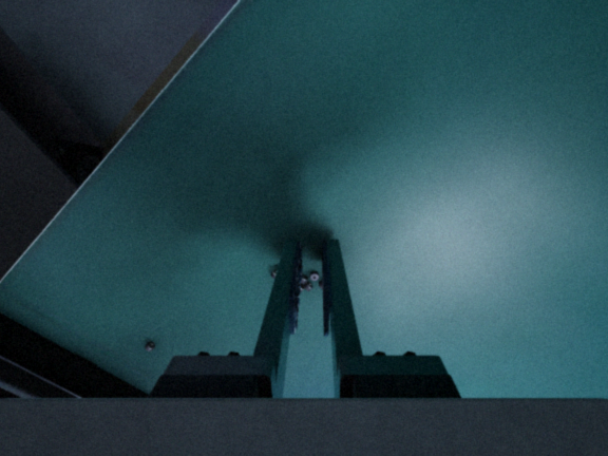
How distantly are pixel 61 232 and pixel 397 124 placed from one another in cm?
19.4

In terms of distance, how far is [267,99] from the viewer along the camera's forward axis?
0.146 meters

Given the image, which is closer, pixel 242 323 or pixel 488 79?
pixel 488 79

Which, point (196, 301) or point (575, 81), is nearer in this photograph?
point (575, 81)

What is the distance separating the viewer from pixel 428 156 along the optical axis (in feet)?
0.495

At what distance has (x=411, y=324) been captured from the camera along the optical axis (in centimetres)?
19.1

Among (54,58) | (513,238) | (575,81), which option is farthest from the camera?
(54,58)

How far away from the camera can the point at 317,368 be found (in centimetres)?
21.0

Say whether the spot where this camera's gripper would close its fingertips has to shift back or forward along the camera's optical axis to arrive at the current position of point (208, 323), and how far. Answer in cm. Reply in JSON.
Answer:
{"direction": "forward", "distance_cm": 3.1}

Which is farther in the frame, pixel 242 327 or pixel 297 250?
pixel 242 327

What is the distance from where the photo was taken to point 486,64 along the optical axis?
0.439 ft

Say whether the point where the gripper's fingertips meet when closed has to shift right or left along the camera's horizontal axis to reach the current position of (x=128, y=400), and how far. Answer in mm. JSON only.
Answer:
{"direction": "left", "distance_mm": 41}

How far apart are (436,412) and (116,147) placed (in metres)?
0.175

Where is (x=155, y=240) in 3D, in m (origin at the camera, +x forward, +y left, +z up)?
(0.178, 0.085, -0.007)

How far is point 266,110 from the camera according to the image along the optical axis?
0.147m

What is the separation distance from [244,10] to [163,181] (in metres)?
0.091

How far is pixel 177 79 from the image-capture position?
145mm

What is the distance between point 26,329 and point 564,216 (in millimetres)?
333

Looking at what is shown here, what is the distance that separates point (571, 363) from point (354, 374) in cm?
21.8

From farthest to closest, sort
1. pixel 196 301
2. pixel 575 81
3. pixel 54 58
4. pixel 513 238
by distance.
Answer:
pixel 54 58, pixel 196 301, pixel 513 238, pixel 575 81

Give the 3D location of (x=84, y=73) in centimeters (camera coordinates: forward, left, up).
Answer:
(80.1, 55.6, 39.4)

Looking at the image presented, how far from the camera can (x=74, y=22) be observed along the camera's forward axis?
2.490 feet

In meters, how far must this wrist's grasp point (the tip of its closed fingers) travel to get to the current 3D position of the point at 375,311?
0.059

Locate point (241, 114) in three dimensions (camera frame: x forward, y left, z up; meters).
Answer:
(0.149, 0.030, 0.055)

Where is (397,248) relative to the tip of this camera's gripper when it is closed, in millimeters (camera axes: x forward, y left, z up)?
(3, -49, 3)

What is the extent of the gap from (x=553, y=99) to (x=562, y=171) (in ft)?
0.121

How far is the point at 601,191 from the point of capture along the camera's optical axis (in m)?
0.152
